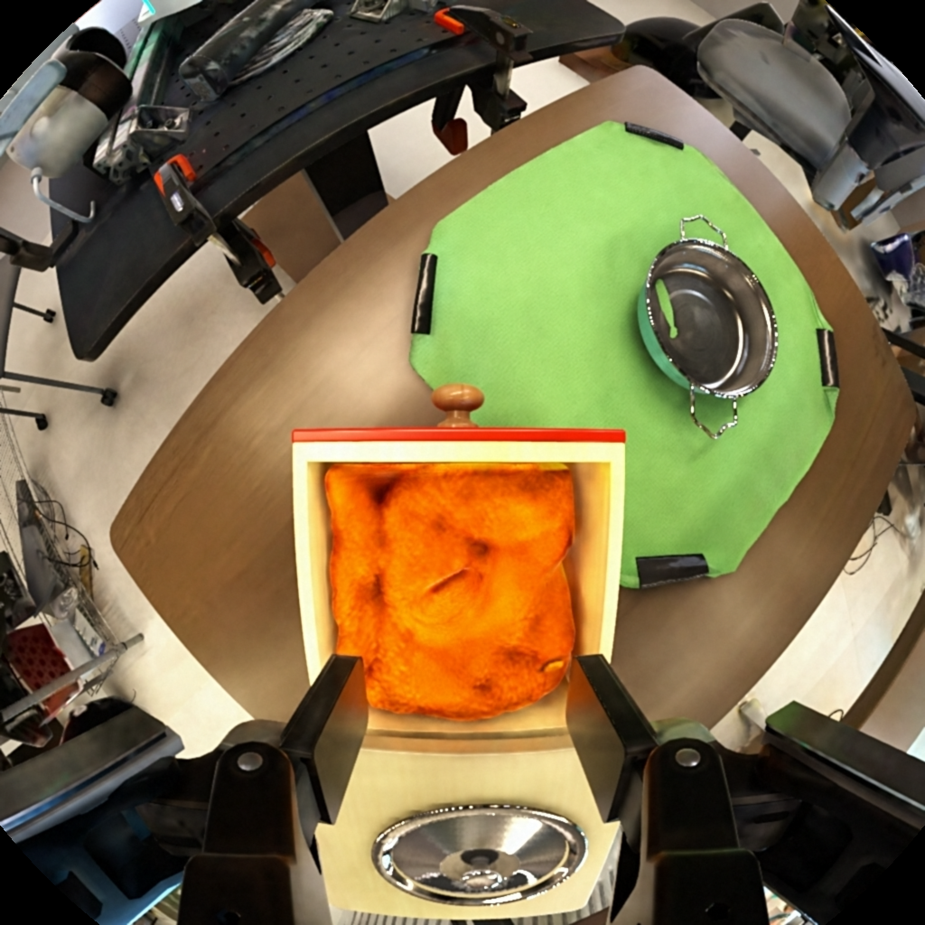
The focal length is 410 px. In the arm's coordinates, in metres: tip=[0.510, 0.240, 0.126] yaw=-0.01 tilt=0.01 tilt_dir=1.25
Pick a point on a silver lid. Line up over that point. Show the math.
Silver lid: pixel (487, 850)
Spot straight below the gripper: (464, 573)
Gap right in the image: about 0.010 m
Gap up in the image: about -0.111 m
Image right, in the arm's axes = (cos(yaw), sin(yaw)) = (cos(-0.01), sin(-0.01)) = (1.000, -0.010)
Image up, in the arm's axes = (-sin(yaw), cos(yaw)) = (0.010, 1.000)
Move = gap right * image right + gap up * image up = 0.010 * (1.000, -0.010) + (-0.111) * (0.010, 1.000) = (0.009, -0.111) m
Target = tip + move = (0.510, 0.240) + (0.009, -0.111) = (0.519, 0.129) m
Distance to move = sqrt(0.009^2 + (-0.111)^2) = 0.111 m
Lined up before moving (within 0.02 m)? 0.111 >= 0.02, so no
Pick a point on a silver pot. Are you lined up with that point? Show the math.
Silver pot: pixel (689, 269)
Spot straight below the gripper: (464, 573)
Gap right in the image: about 0.151 m
Gap up in the image: about 0.182 m
Image right, in the arm's axes = (cos(yaw), sin(yaw)) = (cos(-0.01), sin(-0.01)) = (1.000, -0.010)
Image up, in the arm's axes = (-sin(yaw), cos(yaw)) = (0.010, 1.000)
Move = gap right * image right + gap up * image up = 0.151 * (1.000, -0.010) + 0.182 * (0.010, 1.000) = (0.153, 0.180) m
Target = tip + move = (0.510, 0.240) + (0.153, 0.180) = (0.663, 0.420) m
Distance to move = sqrt(0.153^2 + 0.180^2) = 0.236 m
Lined up (within 0.02 m)? 0.236 >= 0.02, so no
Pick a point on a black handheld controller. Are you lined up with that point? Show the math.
Black handheld controller: pixel (210, 87)
Spot straight below the gripper: (464, 573)
Gap right in the image: about -0.207 m
Gap up in the image: about 0.358 m
Image right, in the arm's axes = (cos(yaw), sin(yaw)) = (cos(-0.01), sin(-0.01)) = (1.000, -0.010)
Image up, in the arm's axes = (-sin(yaw), cos(yaw)) = (0.010, 1.000)
Move = gap right * image right + gap up * image up = -0.207 * (1.000, -0.010) + 0.358 * (0.010, 1.000) = (-0.203, 0.360) m
Target = tip + move = (0.510, 0.240) + (-0.203, 0.360) = (0.307, 0.600) m
Distance to move = sqrt((-0.203)^2 + 0.360^2) = 0.413 m
Lined up (within 0.02 m)? 0.413 >= 0.02, so no
